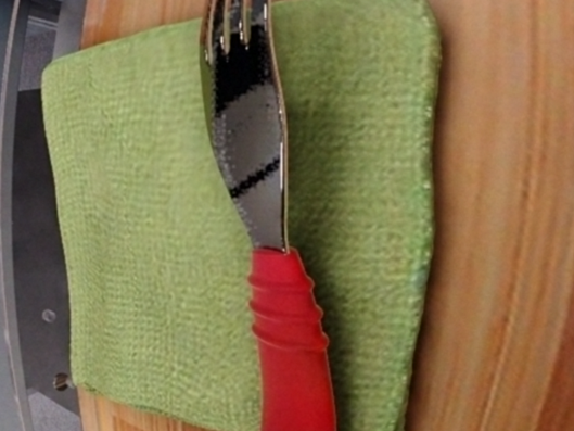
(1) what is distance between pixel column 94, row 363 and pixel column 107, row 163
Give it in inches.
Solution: 2.2 inches
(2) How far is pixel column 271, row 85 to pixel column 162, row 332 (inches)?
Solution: 2.7 inches
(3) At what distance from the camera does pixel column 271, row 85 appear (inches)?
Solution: 2.6 inches
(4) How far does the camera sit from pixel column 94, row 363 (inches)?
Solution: 4.4 inches
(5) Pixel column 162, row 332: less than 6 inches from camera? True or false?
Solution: True
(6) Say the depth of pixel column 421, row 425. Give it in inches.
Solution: 3.5 inches
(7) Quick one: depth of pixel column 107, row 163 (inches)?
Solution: 4.2 inches
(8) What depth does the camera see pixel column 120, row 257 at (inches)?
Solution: 4.3 inches
